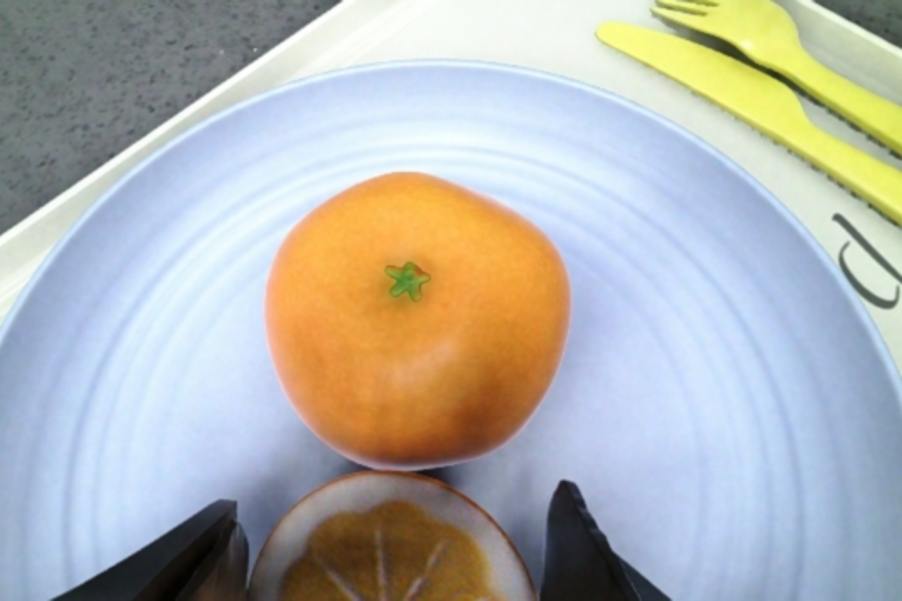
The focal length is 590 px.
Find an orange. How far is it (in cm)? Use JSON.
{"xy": [369, 296], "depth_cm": 11.8}
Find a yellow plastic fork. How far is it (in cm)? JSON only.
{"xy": [770, 24], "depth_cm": 20.5}
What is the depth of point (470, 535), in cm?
11.6
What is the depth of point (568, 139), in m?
0.183
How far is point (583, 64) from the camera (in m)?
0.218
